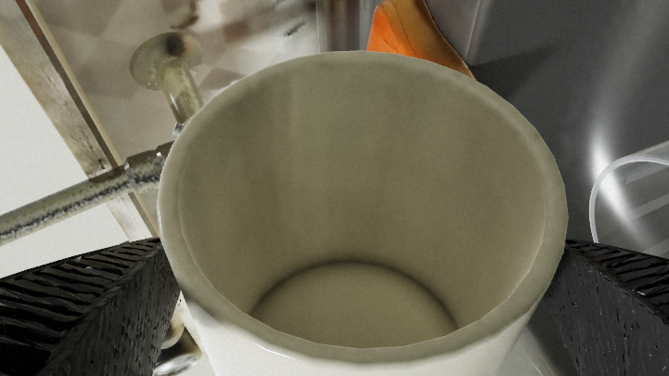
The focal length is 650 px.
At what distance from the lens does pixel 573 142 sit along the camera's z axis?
0.450 meters

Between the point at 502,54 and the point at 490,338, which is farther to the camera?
the point at 502,54

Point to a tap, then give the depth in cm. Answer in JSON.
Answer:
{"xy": [123, 181], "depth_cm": 34.6}

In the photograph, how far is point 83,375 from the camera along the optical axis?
9.0cm

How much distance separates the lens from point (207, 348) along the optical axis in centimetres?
13.2

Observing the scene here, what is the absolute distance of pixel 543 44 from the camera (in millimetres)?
373

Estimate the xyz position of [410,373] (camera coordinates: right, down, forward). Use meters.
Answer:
(0.012, 0.029, 0.103)

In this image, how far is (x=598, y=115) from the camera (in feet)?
1.416

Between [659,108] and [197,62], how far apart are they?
28.0 centimetres

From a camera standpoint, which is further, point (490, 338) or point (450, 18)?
point (450, 18)

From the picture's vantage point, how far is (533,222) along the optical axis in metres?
0.130

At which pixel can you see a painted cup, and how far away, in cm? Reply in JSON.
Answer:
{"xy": [336, 268], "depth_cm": 20.5}

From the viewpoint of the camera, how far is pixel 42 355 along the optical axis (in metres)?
0.086

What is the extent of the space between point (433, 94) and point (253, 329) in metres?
0.072

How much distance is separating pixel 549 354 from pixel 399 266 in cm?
27.4

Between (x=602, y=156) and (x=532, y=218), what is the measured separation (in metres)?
0.348

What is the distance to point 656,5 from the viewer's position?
35.5cm

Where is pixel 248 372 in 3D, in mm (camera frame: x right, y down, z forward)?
(-15, 33, 117)

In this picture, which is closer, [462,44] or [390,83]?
[390,83]
